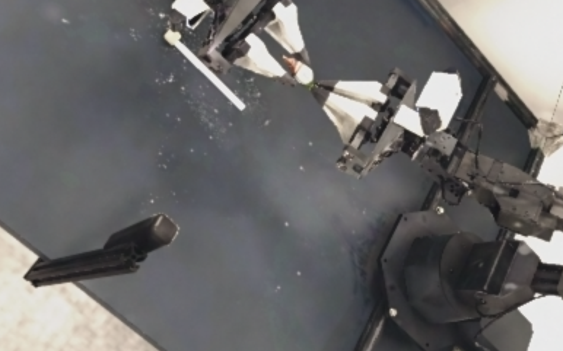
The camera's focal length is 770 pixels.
**Question:** how far away is the point at column 21, row 321 from the camera in this shot
No need to be exact.
**Answer:** About 159 centimetres

**Question:** Which object has the greater depth, the point at column 104, row 345 or the point at column 509, row 111?
**Answer:** The point at column 104, row 345

**Question:** Estimate the camera's range to the point at column 226, row 338. No need to be exact.
**Answer:** About 101 centimetres

**Question:** Straight-line distance, the point at column 544, row 197 to the point at column 509, row 111? No need to be exact.
**Answer:** About 56 centimetres

**Question:** Please report the distance between the lens and the point at column 178, row 54. No need to be exact.
**Answer:** About 103 centimetres

**Question:** Q: distance between the point at column 178, row 54 and the point at column 21, row 321? No need to be exact.
**Answer:** About 81 centimetres

**Question:** what's the real distance the point at column 228, row 69 to the point at column 104, row 345
No need to be exact.
**Answer:** About 98 centimetres

